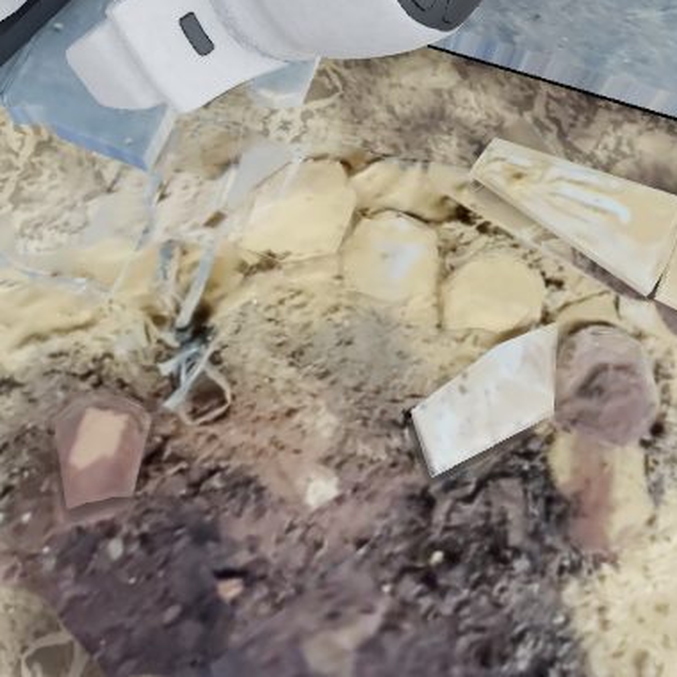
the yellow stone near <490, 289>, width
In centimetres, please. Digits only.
8.9
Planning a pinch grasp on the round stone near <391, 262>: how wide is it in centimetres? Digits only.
9.2
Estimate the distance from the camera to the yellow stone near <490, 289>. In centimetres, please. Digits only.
67.4
